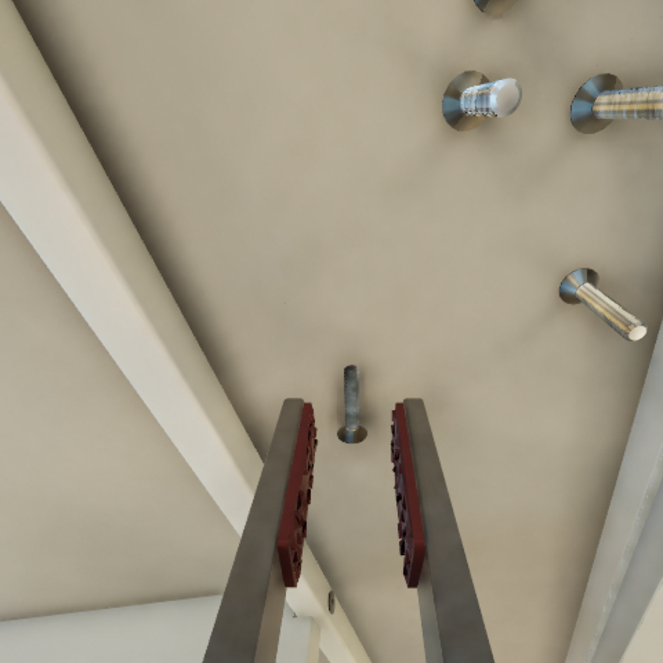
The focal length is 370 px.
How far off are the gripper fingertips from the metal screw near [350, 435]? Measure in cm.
1.8 cm
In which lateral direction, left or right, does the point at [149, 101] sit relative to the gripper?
left
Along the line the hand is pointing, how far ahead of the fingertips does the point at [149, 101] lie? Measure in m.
0.019 m
